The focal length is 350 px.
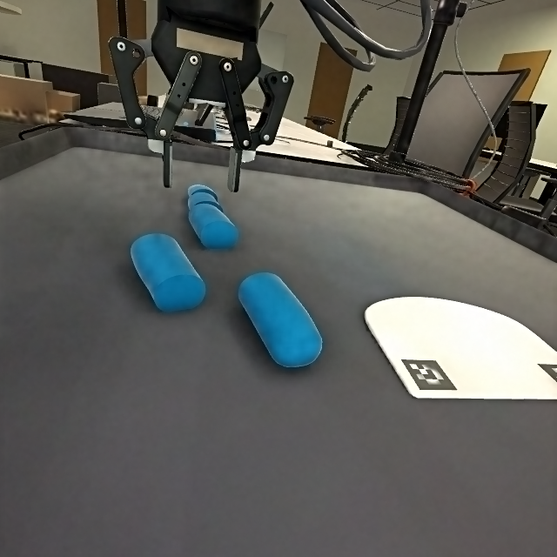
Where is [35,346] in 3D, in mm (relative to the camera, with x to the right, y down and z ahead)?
(-107, 30, 154)

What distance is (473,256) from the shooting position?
0.37 meters

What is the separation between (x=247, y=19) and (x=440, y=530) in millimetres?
304

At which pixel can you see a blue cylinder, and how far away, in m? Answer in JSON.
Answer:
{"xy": [291, 342], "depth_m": 0.159}

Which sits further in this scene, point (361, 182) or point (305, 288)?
point (361, 182)

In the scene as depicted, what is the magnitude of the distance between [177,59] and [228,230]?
0.13m

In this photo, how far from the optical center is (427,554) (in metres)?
0.10

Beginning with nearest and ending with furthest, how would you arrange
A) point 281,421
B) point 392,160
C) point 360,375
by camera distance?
point 281,421 < point 360,375 < point 392,160

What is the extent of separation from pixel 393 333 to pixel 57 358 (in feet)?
0.56

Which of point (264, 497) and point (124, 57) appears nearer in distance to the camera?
point (264, 497)

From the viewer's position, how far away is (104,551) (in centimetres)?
9.3

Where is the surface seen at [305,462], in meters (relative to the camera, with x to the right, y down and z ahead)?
(0.010, 0.066, 0.126)

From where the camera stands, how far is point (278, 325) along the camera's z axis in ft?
0.55

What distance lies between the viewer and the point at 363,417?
149 mm

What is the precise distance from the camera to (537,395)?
17.9cm

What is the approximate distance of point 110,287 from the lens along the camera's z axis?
0.20 m

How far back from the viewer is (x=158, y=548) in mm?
96

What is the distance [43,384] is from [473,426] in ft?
0.59

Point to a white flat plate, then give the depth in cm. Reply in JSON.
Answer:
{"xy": [462, 351], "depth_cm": 20.2}
